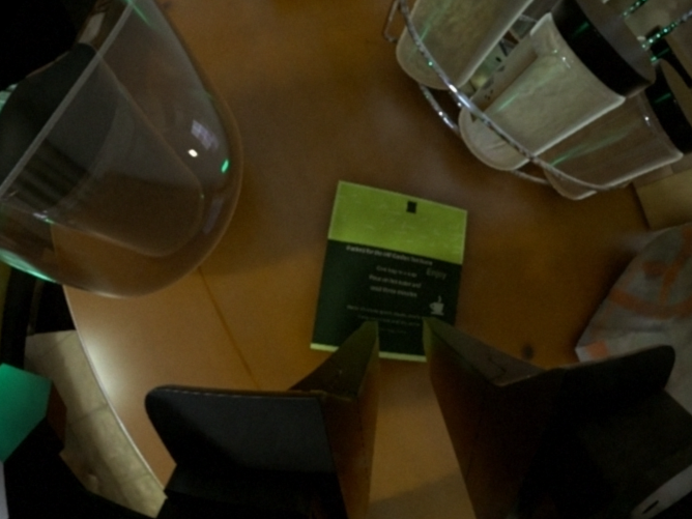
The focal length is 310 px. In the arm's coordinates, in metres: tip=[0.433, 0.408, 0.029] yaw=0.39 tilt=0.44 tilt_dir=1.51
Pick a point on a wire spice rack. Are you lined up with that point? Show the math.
Wire spice rack: at (476, 83)
Spot straight below the gripper: (384, 328)
Gap right in the image: about 0.063 m
Gap up in the image: about 0.134 m
Image right, in the arm's axes = (cos(yaw), sin(yaw)) = (cos(0.39), sin(0.39)) = (0.925, 0.380)
Image up, in the arm's axes = (-sin(yaw), cos(yaw)) = (-0.380, 0.925)
Move = gap right * image right + gap up * image up = 0.063 * (0.925, 0.380) + 0.134 * (-0.380, 0.925) = (0.007, 0.148) m
Target = tip + move = (0.433, 0.408) + (0.007, 0.148) = (0.440, 0.556) m
Length of the move = sqrt(0.007^2 + 0.148^2) = 0.148 m
Lined up (within 0.02 m)? 0.148 >= 0.02, so no
